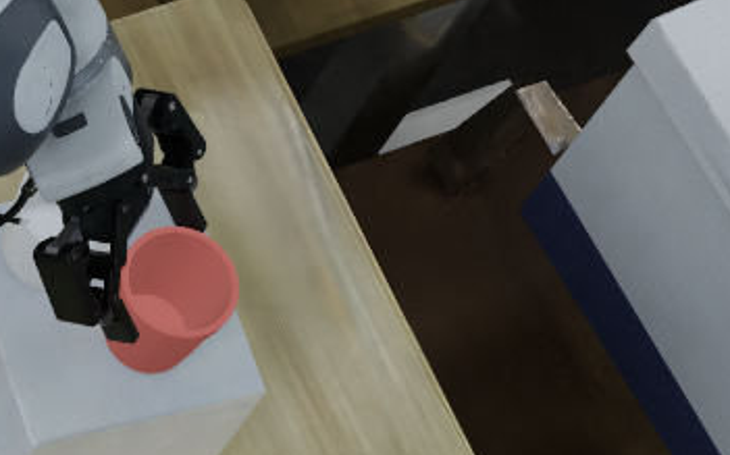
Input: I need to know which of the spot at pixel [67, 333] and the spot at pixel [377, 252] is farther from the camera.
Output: The spot at pixel [377, 252]
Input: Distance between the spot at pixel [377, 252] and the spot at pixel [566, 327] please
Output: 0.5 ft
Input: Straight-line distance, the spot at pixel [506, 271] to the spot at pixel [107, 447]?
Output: 2.6 ft
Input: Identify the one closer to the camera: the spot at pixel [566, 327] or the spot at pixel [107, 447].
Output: The spot at pixel [107, 447]
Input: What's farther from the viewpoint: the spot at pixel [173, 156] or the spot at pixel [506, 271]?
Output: The spot at pixel [506, 271]
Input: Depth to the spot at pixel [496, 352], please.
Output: 11.6 ft
